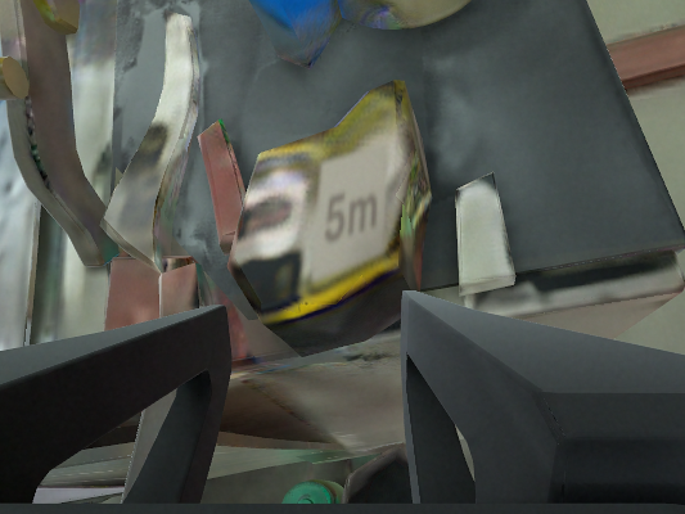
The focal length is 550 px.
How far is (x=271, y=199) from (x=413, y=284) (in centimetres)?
5.9

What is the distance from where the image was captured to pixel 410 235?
0.198 meters

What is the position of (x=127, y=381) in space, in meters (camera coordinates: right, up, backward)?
(-0.026, -0.015, -0.067)

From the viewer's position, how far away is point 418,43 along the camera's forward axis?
25.4 cm

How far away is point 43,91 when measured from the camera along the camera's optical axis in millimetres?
190

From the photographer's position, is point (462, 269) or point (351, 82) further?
point (351, 82)

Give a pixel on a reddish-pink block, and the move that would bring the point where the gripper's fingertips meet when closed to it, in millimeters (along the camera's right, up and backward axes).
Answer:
(225,195), offset (-40, 38, -107)

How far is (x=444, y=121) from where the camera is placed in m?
0.238

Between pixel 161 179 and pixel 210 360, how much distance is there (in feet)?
0.468

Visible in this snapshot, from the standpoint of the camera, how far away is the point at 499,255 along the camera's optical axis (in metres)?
0.202

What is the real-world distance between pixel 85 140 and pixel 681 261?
104.5 cm

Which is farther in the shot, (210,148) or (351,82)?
(351,82)

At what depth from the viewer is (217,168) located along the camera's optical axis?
0.222 metres

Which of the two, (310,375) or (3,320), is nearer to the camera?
(3,320)

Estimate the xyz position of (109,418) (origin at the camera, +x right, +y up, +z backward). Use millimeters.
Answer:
(-26, -18, -63)

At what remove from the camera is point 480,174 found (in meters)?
0.227

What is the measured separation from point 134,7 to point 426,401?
0.265 m

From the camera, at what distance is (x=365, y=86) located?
0.813 feet

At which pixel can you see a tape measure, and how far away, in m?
(334, 210), 0.184 m
